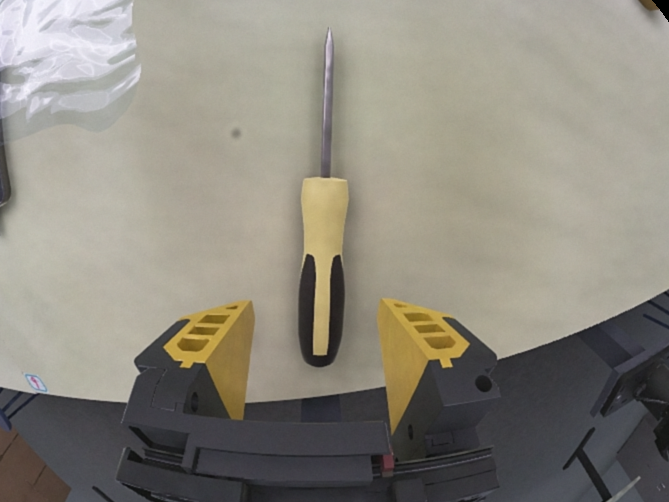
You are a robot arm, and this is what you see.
Q1. Camera distance of the yellow screwdriver seen at (316, 277)?
A1. The camera is 14.9 cm from the yellow screwdriver seen at (316, 277).

Q2. Find: distance between gripper tips and the clear plastic bag seen at (76, 59).
A2. 21.5 cm from the fingertips.

Q3. In this wrist-cam shot, is point (596, 249) right of the fingers?
A3. yes

Q4. Align with point (15, 272): left or right?
A4. Pretty sure it's left.

Q5. From the wrist camera view, how far is point (591, 242) from the fingertips?
A5. Something like 22.3 cm.

